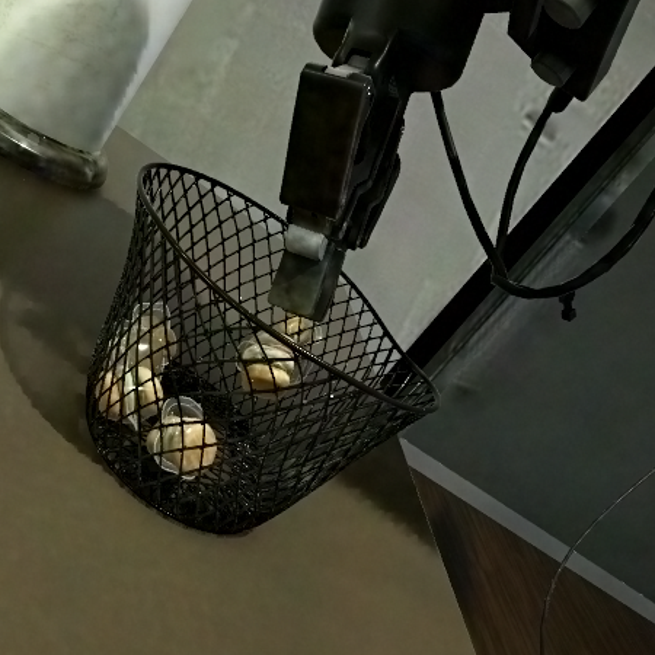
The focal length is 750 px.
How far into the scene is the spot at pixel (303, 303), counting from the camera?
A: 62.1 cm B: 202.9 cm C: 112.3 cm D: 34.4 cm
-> D
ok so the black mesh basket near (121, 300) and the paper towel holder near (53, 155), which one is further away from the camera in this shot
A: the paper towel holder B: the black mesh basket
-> A
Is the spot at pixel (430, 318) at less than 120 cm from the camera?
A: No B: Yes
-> A
